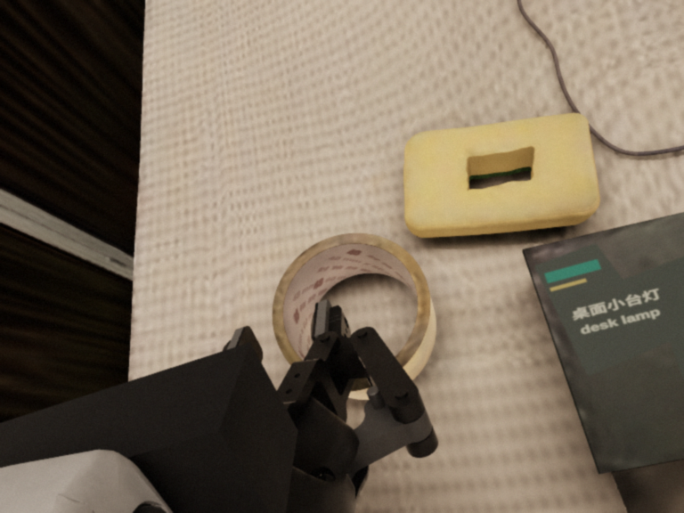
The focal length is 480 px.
Relative to the camera, is the spot at pixel <531, 481> farther off than the mouse cable at <567, 95>?
nope

Less than 0.63 meters between the lens and the yellow tape roll at <298, 286>?
yep

Depth estimate for the yellow sponge at <427, 207>, please.
0.300 meters

So how far away from us is the spot at pixel <508, 268> in this picture?
0.307 meters

From this vantage point, how far off is the spot at pixel <359, 188>?
0.354 meters

I need to know which of the spot at pixel <290, 85> and the spot at pixel <475, 209> is farther from the camera.
the spot at pixel <290, 85>

